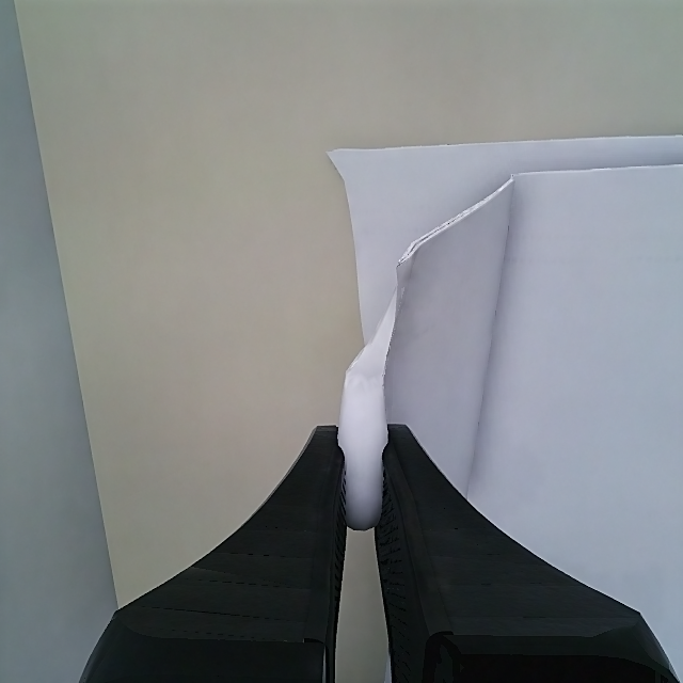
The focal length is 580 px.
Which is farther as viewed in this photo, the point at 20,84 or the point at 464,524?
the point at 20,84

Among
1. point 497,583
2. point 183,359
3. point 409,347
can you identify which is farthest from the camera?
point 183,359

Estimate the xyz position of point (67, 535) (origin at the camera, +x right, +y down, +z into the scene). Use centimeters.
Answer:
(-13.1, 9.3, 27.8)

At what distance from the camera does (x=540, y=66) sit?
0.15m

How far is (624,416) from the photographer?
0.17m

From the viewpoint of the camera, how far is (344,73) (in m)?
0.17

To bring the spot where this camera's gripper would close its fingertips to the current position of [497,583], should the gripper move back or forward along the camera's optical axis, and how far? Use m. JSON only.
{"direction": "back", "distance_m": 0.060}

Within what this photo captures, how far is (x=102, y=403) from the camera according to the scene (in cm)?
26.3

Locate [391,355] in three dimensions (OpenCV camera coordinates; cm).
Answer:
(1.1, 0.3, 12.5)

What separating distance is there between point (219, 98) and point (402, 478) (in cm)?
14.5

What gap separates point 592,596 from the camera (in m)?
0.06

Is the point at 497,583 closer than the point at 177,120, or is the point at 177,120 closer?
the point at 497,583

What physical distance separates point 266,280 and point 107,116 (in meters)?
0.08

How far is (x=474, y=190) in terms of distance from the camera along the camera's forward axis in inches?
6.69

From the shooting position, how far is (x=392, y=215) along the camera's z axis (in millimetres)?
181

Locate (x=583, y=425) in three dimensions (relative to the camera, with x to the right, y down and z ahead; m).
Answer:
(0.075, 0.026, 0.179)

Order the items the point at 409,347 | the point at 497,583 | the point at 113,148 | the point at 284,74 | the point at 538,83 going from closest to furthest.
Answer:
the point at 497,583 → the point at 409,347 → the point at 538,83 → the point at 284,74 → the point at 113,148

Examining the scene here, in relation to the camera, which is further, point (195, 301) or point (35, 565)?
point (35, 565)

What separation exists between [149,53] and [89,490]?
0.666 feet

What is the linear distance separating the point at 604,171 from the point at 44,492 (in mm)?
253

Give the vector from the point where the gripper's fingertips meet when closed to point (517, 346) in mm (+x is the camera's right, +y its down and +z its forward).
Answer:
(50, -25, 54)

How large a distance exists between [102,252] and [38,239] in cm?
2.6

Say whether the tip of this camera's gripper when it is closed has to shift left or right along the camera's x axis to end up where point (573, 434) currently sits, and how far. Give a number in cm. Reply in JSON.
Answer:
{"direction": "right", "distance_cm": 6.8}

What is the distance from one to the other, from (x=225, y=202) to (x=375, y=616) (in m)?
0.19

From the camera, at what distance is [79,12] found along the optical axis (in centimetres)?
19.3

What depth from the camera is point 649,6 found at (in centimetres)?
14.0

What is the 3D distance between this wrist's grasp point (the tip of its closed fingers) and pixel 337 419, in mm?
97
